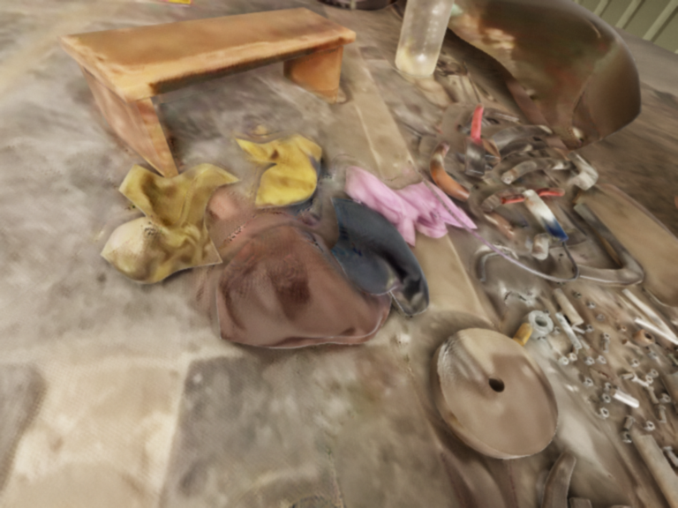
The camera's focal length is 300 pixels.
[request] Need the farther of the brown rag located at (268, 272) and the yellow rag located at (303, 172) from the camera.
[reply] yellow rag
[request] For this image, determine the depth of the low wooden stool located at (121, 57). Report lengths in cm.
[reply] 35.0
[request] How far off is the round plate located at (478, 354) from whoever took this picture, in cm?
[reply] 27.8
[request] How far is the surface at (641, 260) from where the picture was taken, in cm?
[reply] 39.0
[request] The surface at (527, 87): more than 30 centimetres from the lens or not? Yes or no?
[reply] yes
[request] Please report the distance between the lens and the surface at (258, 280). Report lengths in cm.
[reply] 29.1
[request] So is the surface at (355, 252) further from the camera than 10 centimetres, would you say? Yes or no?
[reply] yes
